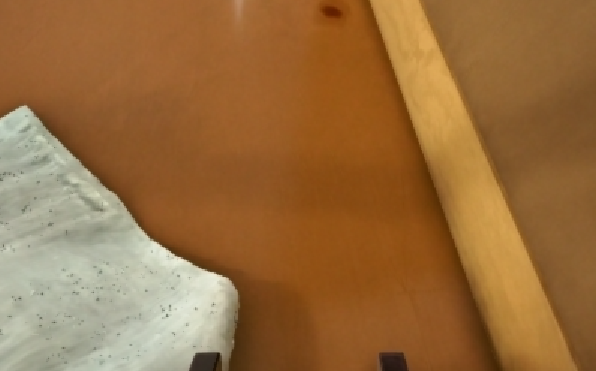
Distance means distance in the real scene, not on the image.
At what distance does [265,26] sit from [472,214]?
16.6cm

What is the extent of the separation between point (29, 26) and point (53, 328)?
182mm

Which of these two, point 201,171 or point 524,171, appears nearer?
point 524,171

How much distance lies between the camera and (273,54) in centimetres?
32.3

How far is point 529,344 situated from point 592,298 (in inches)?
1.42

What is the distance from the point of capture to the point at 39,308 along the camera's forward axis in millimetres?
188

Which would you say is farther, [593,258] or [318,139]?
[318,139]

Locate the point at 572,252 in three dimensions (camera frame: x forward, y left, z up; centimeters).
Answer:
(20.8, -10.1, -2.4)

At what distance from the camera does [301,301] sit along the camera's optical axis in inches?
9.56

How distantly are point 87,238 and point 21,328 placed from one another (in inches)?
2.03

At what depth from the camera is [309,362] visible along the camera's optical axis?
9.03 inches

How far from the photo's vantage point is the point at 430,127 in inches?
11.59

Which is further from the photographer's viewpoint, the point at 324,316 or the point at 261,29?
the point at 261,29

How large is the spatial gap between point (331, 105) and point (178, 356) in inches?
6.58

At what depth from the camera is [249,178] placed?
0.272 meters

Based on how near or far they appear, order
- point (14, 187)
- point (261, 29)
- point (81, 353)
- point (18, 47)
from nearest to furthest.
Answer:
point (81, 353) < point (14, 187) < point (18, 47) < point (261, 29)

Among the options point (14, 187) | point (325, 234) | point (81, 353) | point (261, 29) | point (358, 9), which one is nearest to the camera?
point (81, 353)

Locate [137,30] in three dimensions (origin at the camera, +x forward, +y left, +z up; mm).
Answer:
(311, 89, 86)

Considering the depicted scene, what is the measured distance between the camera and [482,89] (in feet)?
0.848

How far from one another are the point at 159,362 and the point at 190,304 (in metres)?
0.025

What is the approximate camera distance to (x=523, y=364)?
22.8cm

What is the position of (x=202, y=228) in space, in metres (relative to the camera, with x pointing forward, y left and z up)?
(0.252, 0.042, -0.018)

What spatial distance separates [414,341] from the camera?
9.57 inches
